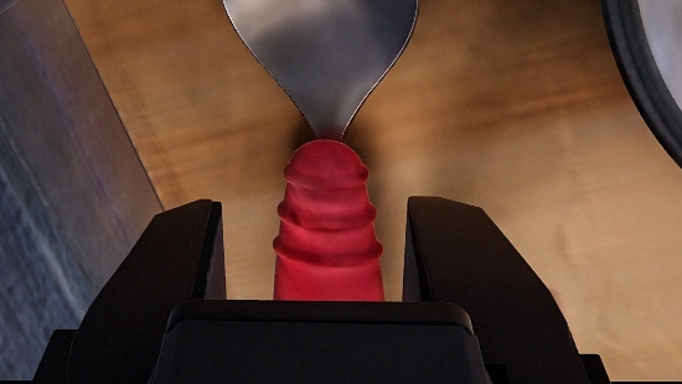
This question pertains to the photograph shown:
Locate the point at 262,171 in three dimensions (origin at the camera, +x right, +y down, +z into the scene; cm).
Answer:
(-1.4, -0.4, 16.9)

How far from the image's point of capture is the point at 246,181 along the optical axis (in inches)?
6.73

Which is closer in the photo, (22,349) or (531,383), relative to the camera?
(531,383)

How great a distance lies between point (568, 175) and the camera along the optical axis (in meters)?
0.160

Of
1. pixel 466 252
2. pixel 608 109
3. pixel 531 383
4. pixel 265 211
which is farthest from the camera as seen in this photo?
pixel 265 211

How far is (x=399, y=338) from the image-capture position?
0.266 ft

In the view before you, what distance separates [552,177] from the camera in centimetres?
16.1

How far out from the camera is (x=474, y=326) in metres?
0.116

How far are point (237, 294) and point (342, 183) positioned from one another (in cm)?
4.1

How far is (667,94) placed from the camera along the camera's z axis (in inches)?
4.69

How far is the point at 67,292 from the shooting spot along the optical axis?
0.180 meters

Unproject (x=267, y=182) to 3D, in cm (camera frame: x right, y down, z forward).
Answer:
(-1.3, -0.2, 17.0)

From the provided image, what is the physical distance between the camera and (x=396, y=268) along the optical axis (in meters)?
0.175

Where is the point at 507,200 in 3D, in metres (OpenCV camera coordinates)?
(0.029, 0.001, 0.164)

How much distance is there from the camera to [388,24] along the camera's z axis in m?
0.148

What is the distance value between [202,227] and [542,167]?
5.8 centimetres

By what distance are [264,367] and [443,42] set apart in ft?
0.286

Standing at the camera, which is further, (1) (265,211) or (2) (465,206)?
(1) (265,211)

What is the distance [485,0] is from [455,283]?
4.8 cm

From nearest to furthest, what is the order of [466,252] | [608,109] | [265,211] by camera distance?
[466,252] → [608,109] → [265,211]

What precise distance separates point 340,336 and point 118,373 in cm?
3.9

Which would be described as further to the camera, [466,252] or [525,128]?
[525,128]

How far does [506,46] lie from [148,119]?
2.51 inches
